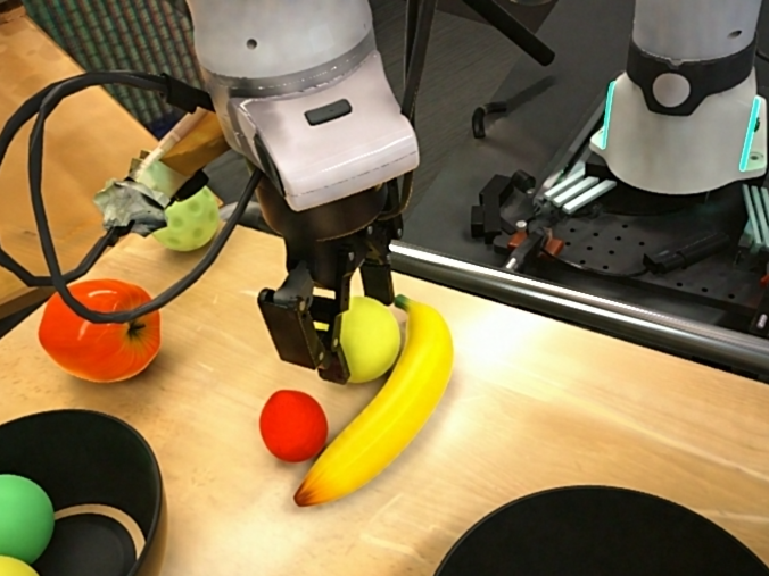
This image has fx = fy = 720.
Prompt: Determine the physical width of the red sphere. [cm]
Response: approx. 4.4 centimetres

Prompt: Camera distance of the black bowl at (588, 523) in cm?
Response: approx. 37.9 centimetres

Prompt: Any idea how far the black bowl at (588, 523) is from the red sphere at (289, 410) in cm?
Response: approx. 18.8 centimetres

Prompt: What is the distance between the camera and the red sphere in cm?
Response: approx. 45.2 centimetres

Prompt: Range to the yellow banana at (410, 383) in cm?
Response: approx. 46.9 centimetres

